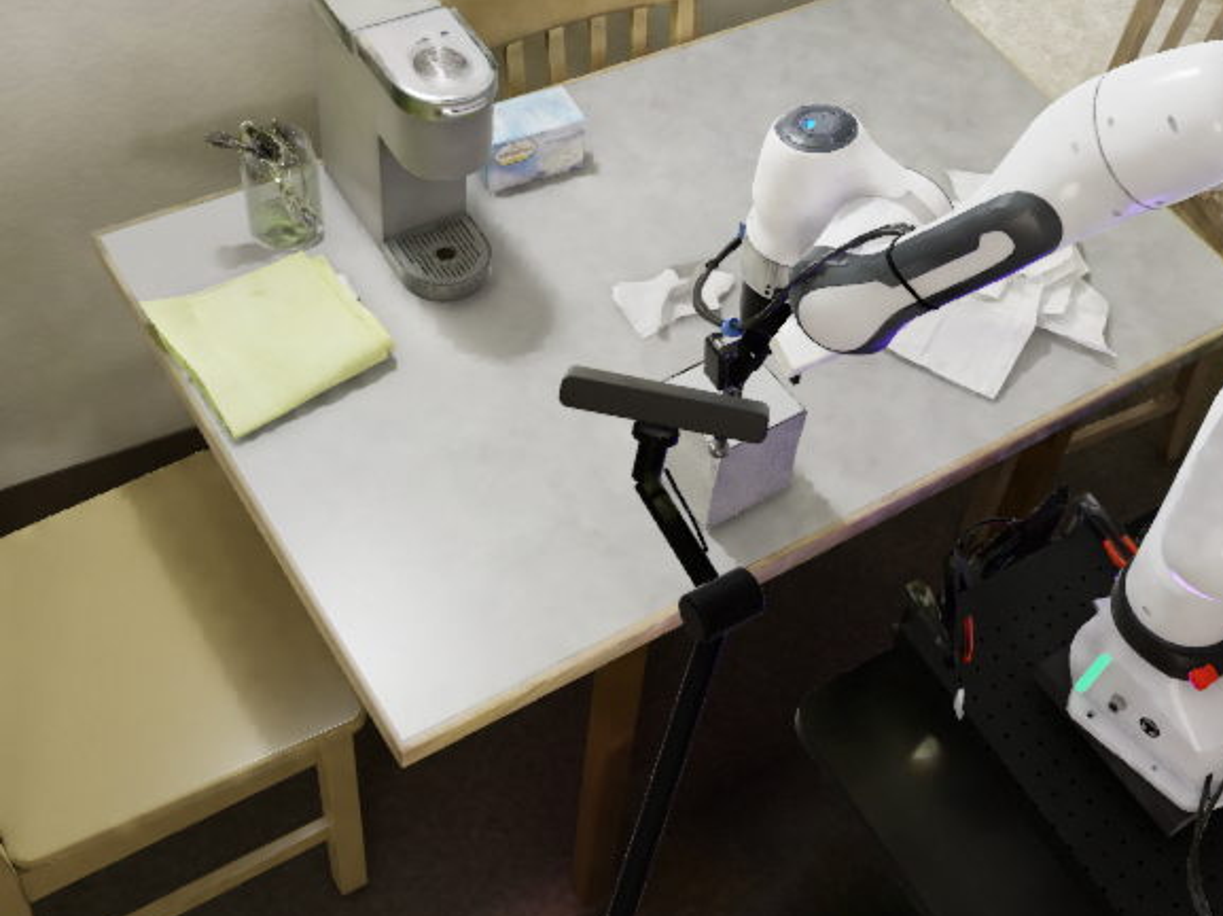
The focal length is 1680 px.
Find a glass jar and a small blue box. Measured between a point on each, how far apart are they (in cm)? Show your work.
Glass jar: pixel (295, 187), depth ≈ 186.2 cm
Small blue box: pixel (547, 117), depth ≈ 203.2 cm
Offset across the image ≈ 27.2 cm
Depth offset = 203.2 − 186.2 = 17.0 cm
Total distance = √(offset across the image² + depth offset²) = √(27.2² + 17.0²) = 32.1 cm
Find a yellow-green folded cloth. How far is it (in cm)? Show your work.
Location: (253, 350)
Edges: (186, 372), (349, 284)
Span in pixels = √((349 − 186)² + (372 − 284)²) = 185 px
Physical span ≈ 20.0 cm
Distance from the camera = focal length × physical span ÷ span in pixels = 1680 × 20.0 ÷ 185 = 181.6 cm
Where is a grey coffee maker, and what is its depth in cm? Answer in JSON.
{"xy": [410, 54], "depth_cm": 173.2}
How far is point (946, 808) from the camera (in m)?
1.65
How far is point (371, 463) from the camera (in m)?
1.76
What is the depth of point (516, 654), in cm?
164.7
